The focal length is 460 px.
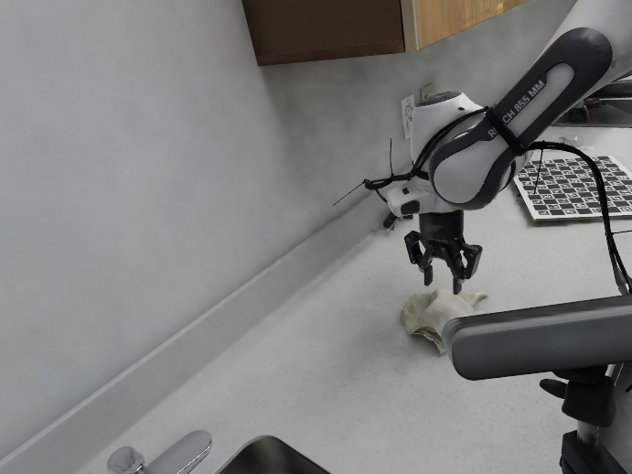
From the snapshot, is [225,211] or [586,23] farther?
[225,211]

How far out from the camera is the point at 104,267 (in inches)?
28.92

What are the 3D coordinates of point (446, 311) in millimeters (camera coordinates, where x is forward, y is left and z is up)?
(855, -245, -140)

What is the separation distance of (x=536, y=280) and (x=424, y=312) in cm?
26.7

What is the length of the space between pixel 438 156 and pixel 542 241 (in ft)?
1.948

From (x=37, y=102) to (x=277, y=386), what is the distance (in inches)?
23.03

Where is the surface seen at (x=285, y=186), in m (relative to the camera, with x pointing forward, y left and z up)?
(1.002, 0.066, 0.110)

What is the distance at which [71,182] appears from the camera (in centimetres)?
67.6

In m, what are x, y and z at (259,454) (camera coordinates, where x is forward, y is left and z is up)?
(0.772, 0.097, -0.370)

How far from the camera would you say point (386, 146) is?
125.8 centimetres

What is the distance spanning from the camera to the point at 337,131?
1095 mm

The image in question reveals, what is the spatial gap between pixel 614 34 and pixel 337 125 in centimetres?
67.7

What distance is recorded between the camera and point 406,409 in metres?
0.726

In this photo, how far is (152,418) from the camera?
81.8 cm

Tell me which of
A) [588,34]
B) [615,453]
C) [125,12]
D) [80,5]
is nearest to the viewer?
[588,34]

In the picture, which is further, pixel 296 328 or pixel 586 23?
pixel 296 328

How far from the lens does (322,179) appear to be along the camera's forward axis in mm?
1087

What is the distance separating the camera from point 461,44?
1462 millimetres

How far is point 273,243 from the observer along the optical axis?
1.004 metres

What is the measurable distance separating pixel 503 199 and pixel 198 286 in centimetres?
86.6

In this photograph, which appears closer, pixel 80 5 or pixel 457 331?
pixel 457 331

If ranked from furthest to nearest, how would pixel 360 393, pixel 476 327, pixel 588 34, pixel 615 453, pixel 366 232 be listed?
pixel 615 453 → pixel 366 232 → pixel 360 393 → pixel 588 34 → pixel 476 327

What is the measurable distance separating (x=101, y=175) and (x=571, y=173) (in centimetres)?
120.4
